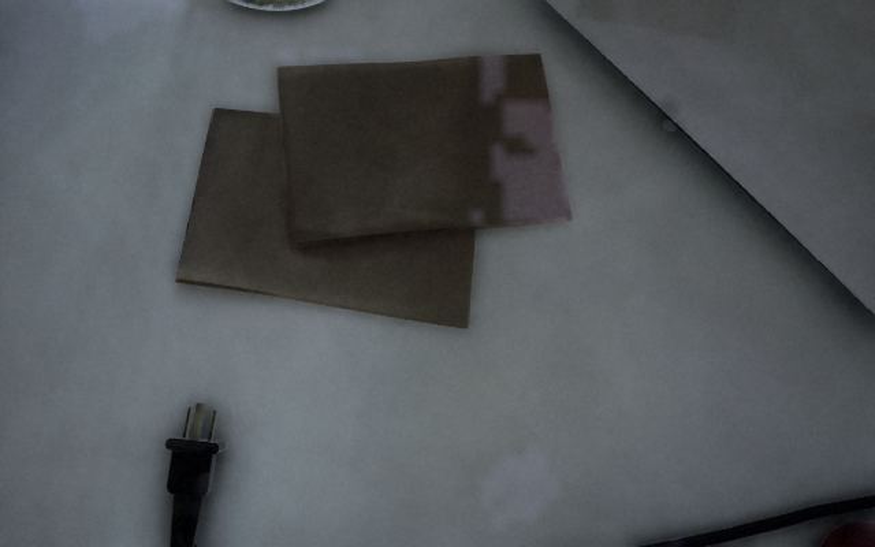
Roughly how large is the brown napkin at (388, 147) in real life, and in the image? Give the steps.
Actual span ≈ 16.3 cm
Endpoints: (285, 157), (555, 131)
Span in the image = sqrt((555 - 285)^2 + (157 - 131)^2) = 271 px
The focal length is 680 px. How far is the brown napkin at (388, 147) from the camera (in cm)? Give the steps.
Distance from the camera = focal length * actual span / span in the image = 680 * 16.3 / 271 = 40.9 cm
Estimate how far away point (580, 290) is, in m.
0.41
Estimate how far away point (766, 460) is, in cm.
40.7
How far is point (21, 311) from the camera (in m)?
0.36
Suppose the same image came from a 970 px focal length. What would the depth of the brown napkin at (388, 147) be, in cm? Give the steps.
Distance from the camera = focal length * actual span / span in the image = 970 * 16.3 / 271 = 58.3 cm
